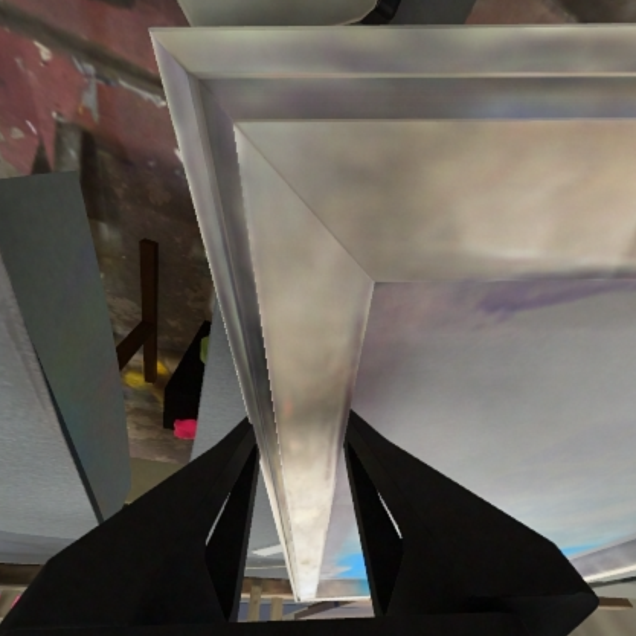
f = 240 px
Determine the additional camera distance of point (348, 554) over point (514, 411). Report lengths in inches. 6.5 inches.
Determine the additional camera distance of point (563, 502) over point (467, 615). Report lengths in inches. 7.4 inches.
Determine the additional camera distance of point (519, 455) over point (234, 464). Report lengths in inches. 3.8 inches.
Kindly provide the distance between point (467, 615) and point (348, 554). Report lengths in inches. 15.4 inches.
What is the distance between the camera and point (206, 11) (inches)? 1.7 inches.
